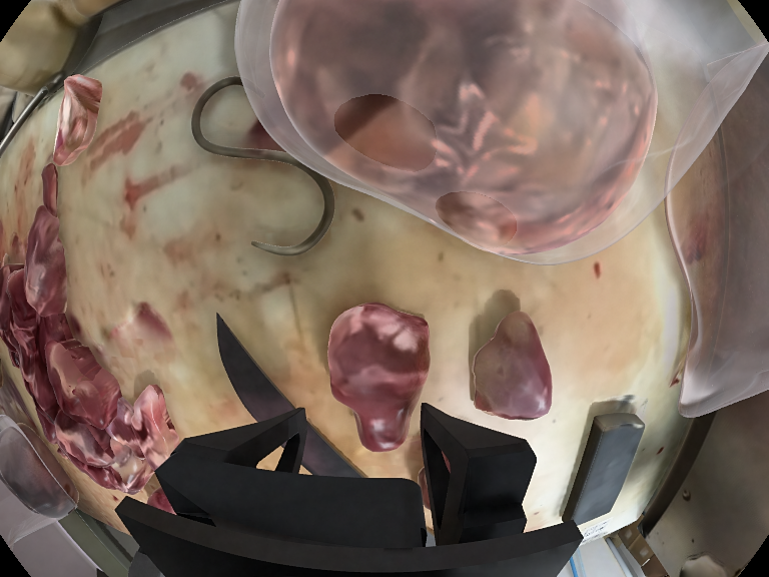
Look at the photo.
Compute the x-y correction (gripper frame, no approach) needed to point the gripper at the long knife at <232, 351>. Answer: It's 7.2 centimetres to the left and 2.7 centimetres up.
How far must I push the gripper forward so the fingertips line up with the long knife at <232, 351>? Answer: Roughly 1.5 centimetres.
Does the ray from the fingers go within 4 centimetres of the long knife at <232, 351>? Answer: no
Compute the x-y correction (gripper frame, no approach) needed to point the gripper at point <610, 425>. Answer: Aligning the claw with point <610, 425> in the tool frame takes 15.9 centimetres to the right and 2.8 centimetres down.
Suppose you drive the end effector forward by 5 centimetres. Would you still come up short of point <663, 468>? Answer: no
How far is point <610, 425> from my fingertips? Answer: I'd put it at 16.2 centimetres.
